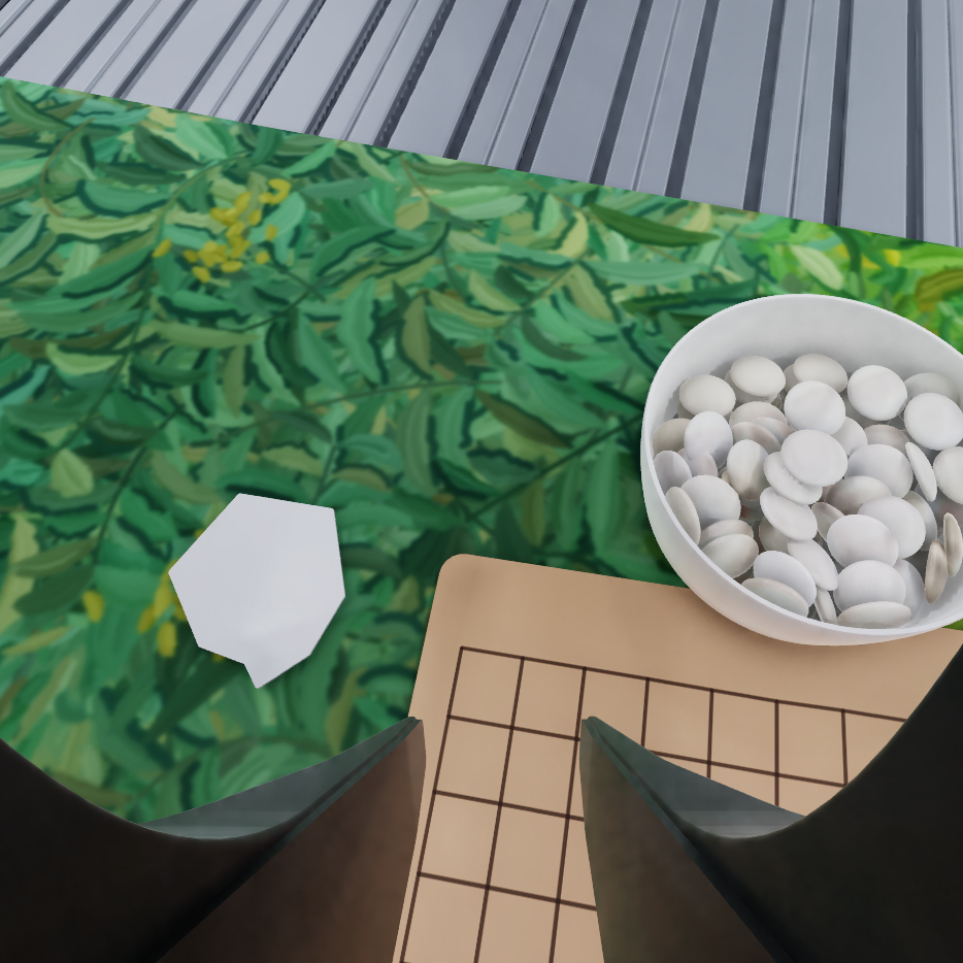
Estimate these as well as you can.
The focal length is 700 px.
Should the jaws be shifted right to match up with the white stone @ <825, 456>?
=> Yes
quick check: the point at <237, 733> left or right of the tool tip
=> Left
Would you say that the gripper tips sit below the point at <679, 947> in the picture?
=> No
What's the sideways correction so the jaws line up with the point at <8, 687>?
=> Left 18.3 cm
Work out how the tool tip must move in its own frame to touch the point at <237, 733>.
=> Left 9.6 cm, down 10.3 cm, forward 8.3 cm
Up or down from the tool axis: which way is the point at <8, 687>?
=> Down
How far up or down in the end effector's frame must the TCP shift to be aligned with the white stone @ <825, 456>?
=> Down 1.1 cm
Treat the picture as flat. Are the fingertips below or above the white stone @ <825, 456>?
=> Below
